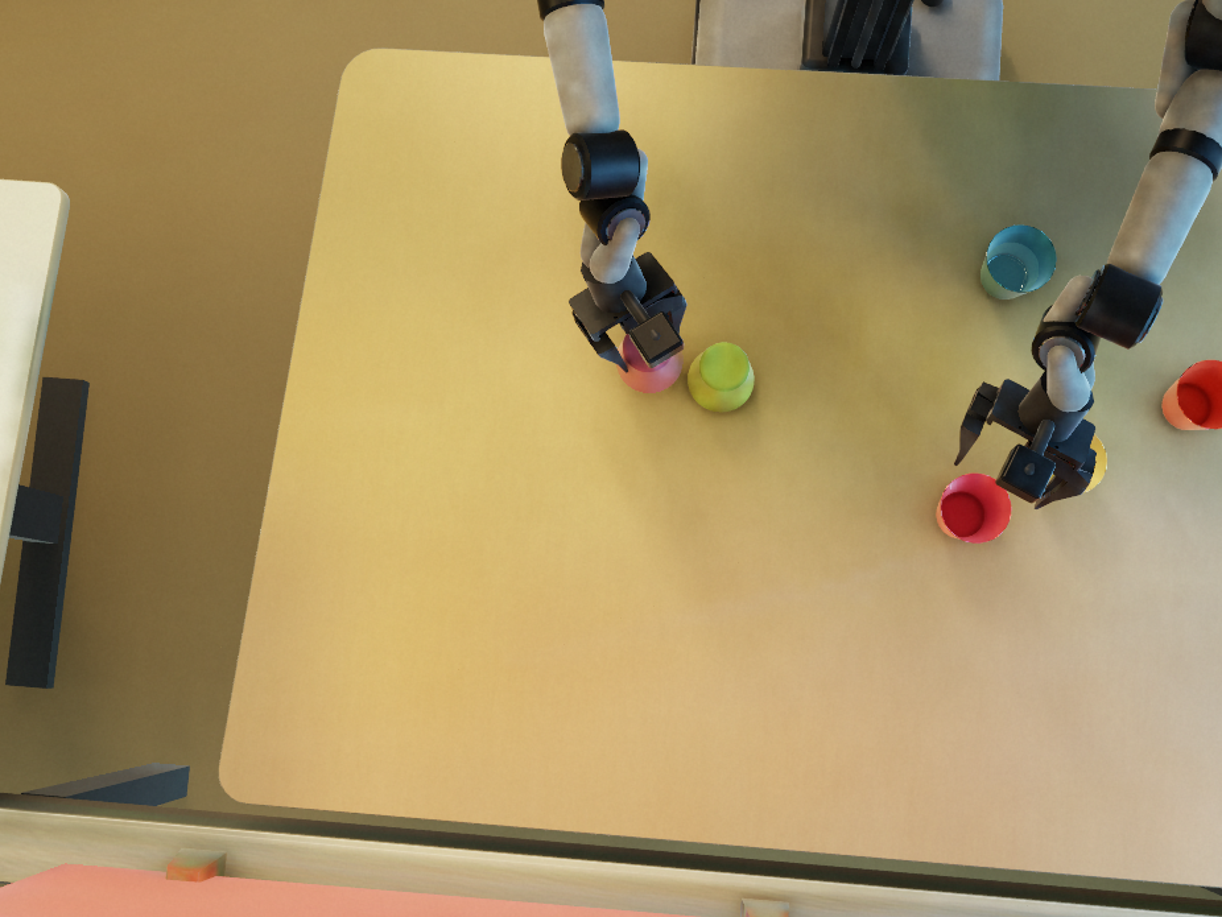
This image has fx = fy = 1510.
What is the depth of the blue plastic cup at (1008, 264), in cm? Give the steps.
Real size ≈ 9.0 cm
Edge pixels: (980, 279), (1051, 243)
Size in the image = √((1051 − 980)² + (279 − 243)²) = 80 px
Distance from the camera = focal length × real size ÷ size in the image = 1510 × 9.0 ÷ 80 = 169.9 cm
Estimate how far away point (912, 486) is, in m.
1.713
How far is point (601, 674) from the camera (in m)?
1.705
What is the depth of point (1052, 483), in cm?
155.8
